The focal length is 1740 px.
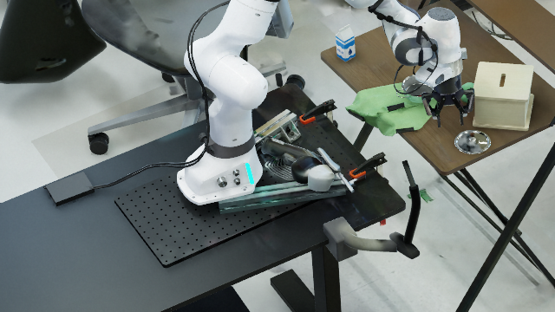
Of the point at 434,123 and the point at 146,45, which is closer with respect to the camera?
the point at 434,123

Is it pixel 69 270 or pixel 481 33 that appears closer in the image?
pixel 69 270

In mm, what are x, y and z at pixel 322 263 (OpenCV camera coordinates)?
(125, 303, 4898)

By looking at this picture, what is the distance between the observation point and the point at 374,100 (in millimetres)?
4833

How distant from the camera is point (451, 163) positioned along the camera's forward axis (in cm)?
462.4

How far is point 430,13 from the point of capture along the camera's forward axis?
4.439 m

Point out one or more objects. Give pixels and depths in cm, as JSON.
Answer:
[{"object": "blue white milk carton", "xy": [345, 48], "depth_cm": 494.2}, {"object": "wooden box", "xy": [502, 109], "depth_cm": 467.3}, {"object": "green cloth", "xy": [381, 101], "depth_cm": 482.2}]

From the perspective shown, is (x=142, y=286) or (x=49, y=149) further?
(x=49, y=149)

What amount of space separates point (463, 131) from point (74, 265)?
1115mm

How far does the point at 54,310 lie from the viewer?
4312 mm

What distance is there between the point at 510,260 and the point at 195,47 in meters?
1.466

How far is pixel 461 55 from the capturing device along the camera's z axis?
4.509 meters

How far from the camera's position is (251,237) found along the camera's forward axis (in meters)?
4.459

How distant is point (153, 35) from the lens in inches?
214.19

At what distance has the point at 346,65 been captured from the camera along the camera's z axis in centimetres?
496.5

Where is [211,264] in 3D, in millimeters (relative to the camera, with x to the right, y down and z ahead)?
(-167, 274, 4394)

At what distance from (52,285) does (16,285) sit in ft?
0.306

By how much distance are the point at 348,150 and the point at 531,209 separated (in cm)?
102.2
